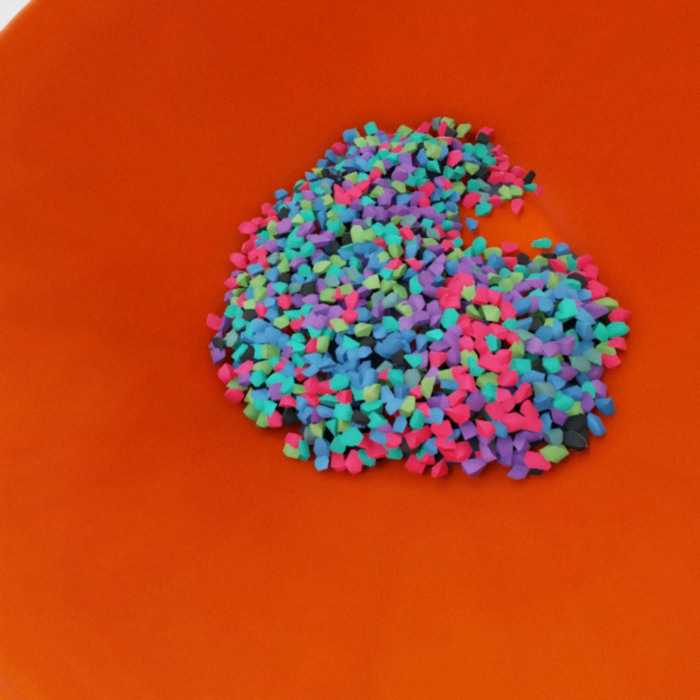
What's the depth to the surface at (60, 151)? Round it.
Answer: 0.09 m.
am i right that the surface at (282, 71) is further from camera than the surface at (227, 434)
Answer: Yes.
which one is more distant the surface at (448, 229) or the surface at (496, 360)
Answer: The surface at (448, 229).
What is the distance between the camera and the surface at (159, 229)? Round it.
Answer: 0.11 m.
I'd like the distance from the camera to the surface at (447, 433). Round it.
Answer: 0.09 m.
